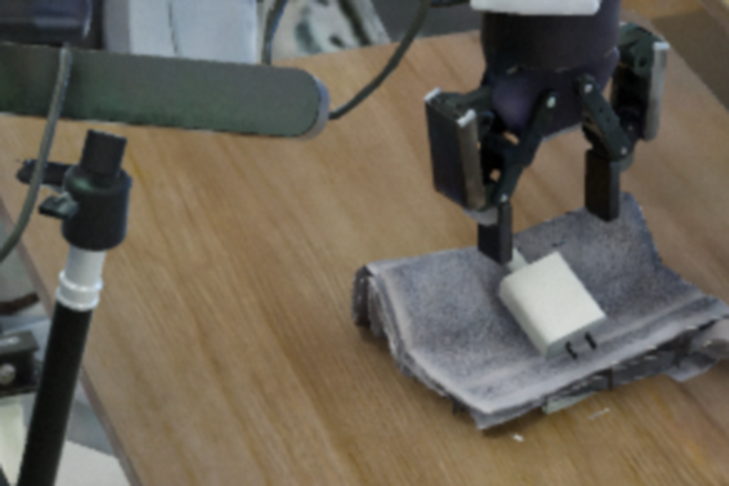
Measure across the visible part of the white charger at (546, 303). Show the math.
True size ≈ 4.0 cm
Edges: (520, 324), (579, 280)
Size in the image = sqrt((579 - 520)^2 + (324 - 280)^2) = 74 px
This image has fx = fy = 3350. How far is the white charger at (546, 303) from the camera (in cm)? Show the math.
Depth = focal length * true size / size in the image = 3350 * 4.0 / 74 = 181.1 cm
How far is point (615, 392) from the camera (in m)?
1.804
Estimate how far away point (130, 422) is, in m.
1.767
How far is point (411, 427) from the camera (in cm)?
177.0
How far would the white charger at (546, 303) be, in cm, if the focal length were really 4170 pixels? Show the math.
Depth = focal length * true size / size in the image = 4170 * 4.0 / 74 = 225.4 cm
